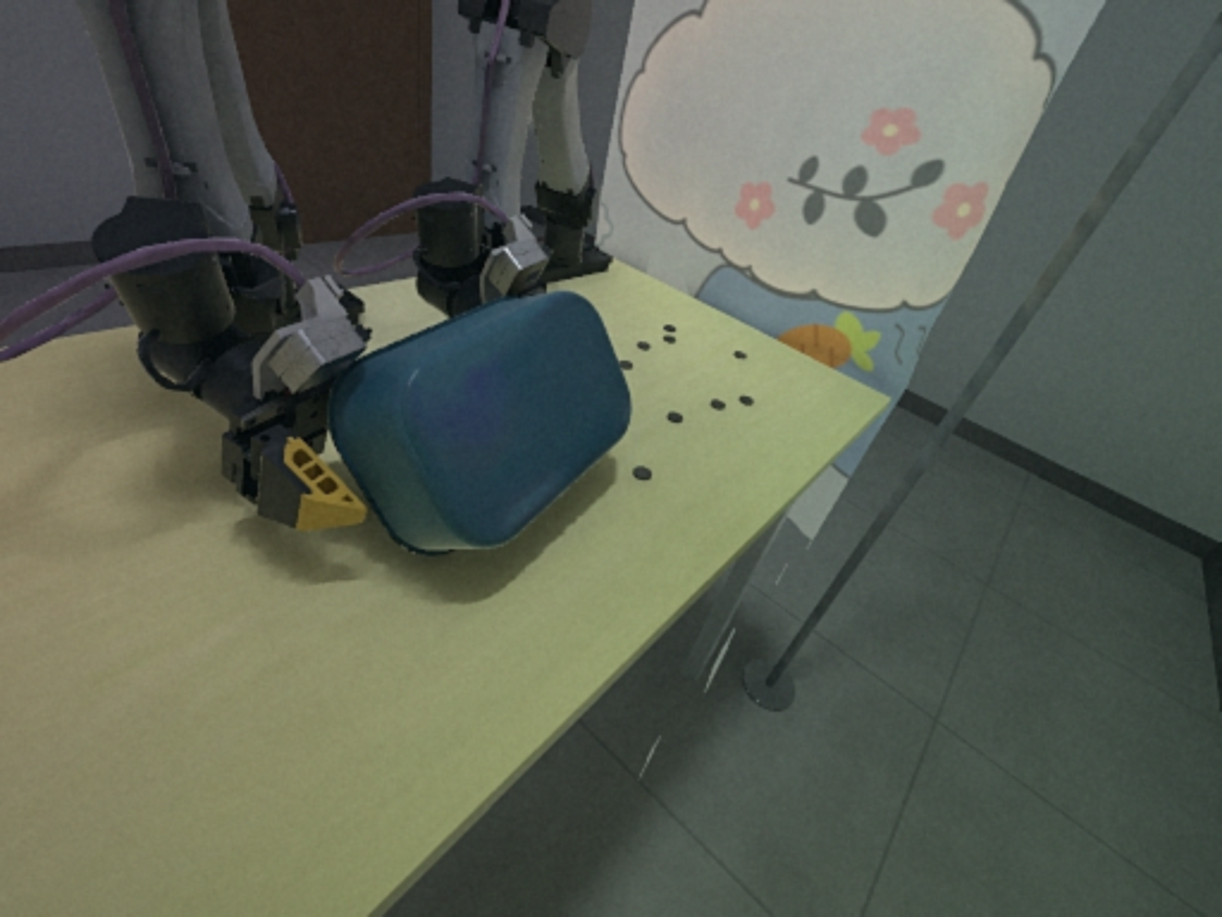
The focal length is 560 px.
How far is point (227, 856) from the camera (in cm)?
26.7
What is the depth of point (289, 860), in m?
0.270
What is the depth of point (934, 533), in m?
1.828
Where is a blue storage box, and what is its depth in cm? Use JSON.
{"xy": [411, 442], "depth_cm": 33.7}
